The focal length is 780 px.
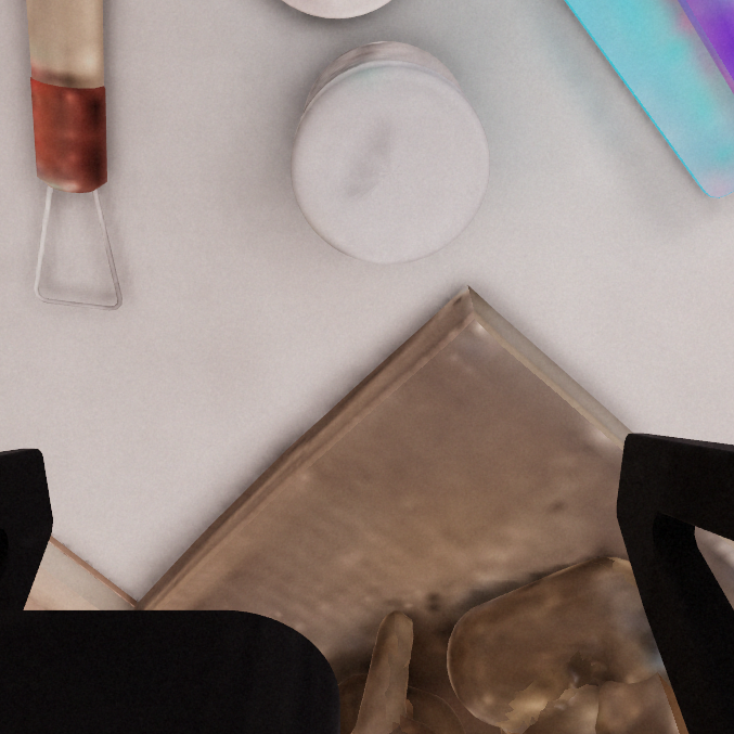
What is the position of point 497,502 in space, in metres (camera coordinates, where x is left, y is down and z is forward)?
(-0.056, 0.059, 0.337)

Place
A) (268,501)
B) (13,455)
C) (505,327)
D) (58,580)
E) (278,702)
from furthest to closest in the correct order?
(58,580) > (268,501) > (505,327) > (13,455) > (278,702)

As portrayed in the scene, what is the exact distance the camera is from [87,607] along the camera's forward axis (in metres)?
0.379

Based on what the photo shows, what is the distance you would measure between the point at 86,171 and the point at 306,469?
0.144 metres

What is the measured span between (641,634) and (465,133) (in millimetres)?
216

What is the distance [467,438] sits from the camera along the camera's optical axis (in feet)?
1.048

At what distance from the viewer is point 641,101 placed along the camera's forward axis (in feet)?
0.899

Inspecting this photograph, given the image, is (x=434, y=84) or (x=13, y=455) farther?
(x=434, y=84)

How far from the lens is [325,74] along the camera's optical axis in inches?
10.03

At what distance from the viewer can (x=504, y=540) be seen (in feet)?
1.144

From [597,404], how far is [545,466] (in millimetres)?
36

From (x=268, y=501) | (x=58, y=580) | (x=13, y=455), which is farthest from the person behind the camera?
(x=58, y=580)

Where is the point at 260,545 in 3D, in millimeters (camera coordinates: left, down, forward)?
(48, 80, 349)

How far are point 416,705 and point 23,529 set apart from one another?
27.5 centimetres

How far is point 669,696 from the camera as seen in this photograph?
30.1 cm

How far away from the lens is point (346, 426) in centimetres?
31.8

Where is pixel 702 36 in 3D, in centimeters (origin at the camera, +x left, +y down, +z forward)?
(-11.2, -11.0, 26.0)

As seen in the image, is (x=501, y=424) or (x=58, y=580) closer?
(x=501, y=424)

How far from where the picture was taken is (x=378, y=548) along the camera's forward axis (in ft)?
1.149

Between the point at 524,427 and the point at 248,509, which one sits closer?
the point at 524,427

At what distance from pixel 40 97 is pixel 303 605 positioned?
0.798 feet

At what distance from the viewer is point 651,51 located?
266 mm
